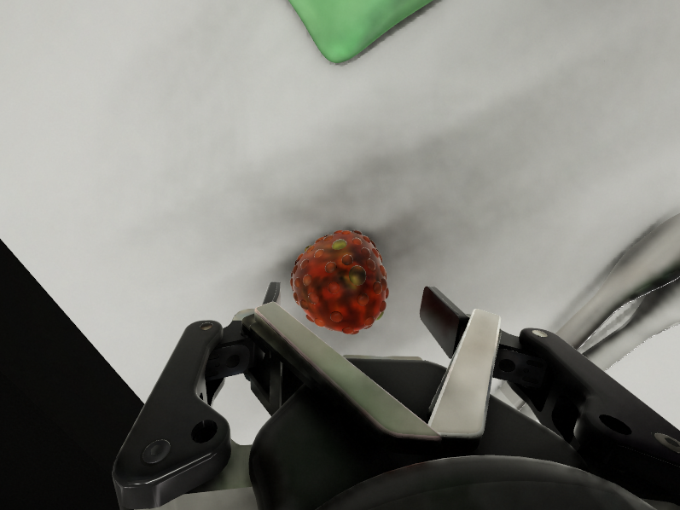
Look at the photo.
<question>Looking at this photo, what's the depth of the surface at (67, 319) in millimetres?</question>
<answer>919 millimeters.</answer>
<question>What's the z-distance of the surface at (608, 152) from the camera in millimetres?</question>
<answer>219 millimeters.</answer>
<question>Is the surface at (85, 448) set back farther from the camera than the surface at (225, 94)?</question>
<answer>Yep.</answer>
<question>Distance from the surface at (90, 252) to the surface at (503, 180) in millimetres?</question>
<answer>316 millimeters.</answer>
<question>Find the distance between the surface at (90, 252) and the camera. (Unit: millimetres)</question>
<answer>182 millimeters.</answer>
<question>Please estimate how far the surface at (608, 152) lies from the surface at (67, 319). (Unit: millimetres)</question>
<answer>1462 millimeters.</answer>
